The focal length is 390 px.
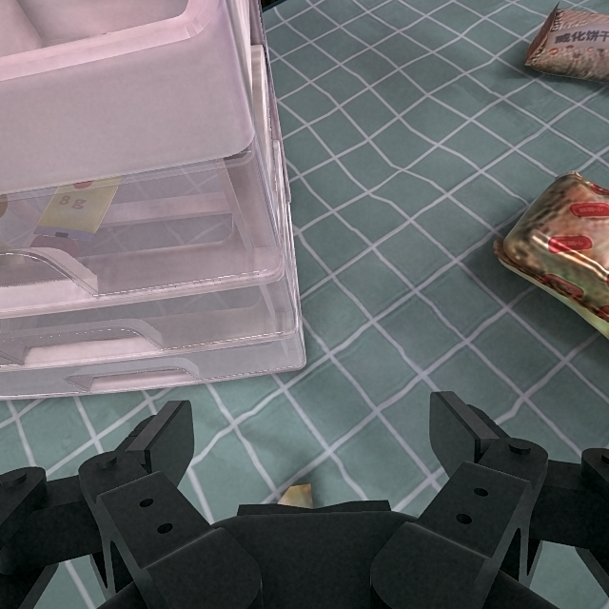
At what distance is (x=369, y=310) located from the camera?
0.279m

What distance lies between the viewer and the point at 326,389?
0.257m

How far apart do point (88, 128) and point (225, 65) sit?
33 mm

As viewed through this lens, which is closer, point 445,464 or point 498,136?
point 445,464

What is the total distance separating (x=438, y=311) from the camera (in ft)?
0.905

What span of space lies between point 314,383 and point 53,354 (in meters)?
0.151

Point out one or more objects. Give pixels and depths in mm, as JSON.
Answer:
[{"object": "brown snack packet", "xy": [580, 31], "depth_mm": 340}]

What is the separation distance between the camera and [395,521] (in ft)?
0.243

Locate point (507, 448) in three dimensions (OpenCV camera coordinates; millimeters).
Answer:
(50, 35, 96)

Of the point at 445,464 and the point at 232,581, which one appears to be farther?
the point at 445,464

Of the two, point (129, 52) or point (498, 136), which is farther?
point (498, 136)

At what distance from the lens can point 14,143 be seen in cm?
8.5

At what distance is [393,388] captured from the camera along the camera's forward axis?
25.5 cm

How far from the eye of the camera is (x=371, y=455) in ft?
0.781

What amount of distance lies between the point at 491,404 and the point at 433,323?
6.3cm

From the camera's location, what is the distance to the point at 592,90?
0.356 m

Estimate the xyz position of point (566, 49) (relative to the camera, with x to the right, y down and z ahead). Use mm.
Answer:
(229, -223, 345)

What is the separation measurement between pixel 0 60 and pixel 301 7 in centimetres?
46.9
